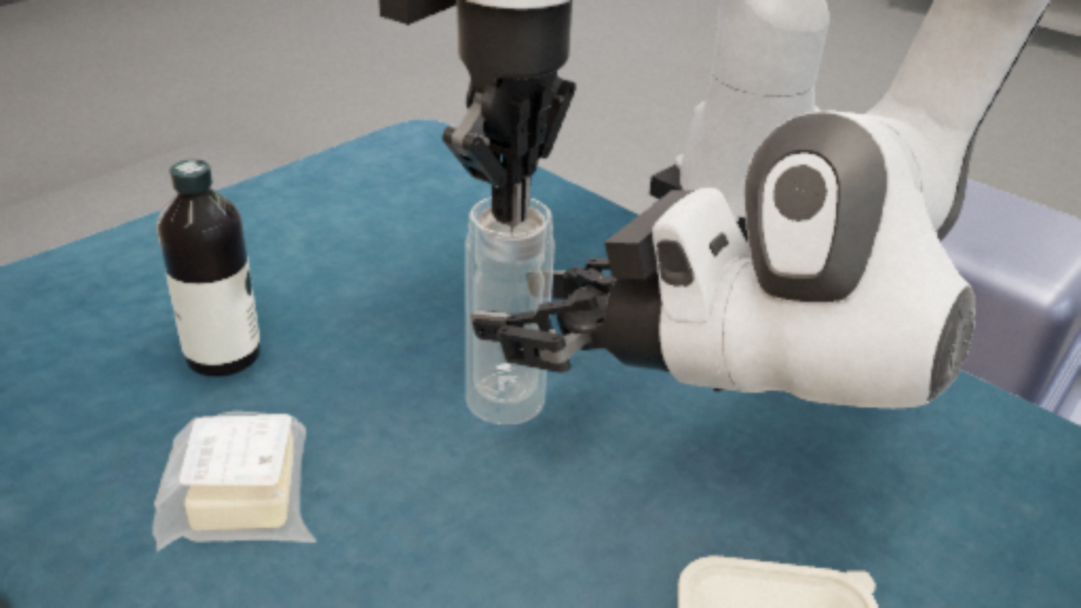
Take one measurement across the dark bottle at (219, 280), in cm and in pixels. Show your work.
Real span ≈ 6.4 cm
Edge pixels: (169, 289), (250, 276)
Span in pixels = sqrt((250 - 169)^2 + (289 - 276)^2) = 82 px
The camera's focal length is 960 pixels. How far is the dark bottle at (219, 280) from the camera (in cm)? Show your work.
Depth = focal length * real span / span in pixels = 960 * 6.4 / 82 = 74.9 cm
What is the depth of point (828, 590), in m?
0.63
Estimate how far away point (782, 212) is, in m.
0.56
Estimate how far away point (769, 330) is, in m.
0.59
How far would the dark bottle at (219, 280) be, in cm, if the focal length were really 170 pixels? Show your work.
Depth = focal length * real span / span in pixels = 170 * 6.4 / 82 = 13.3 cm
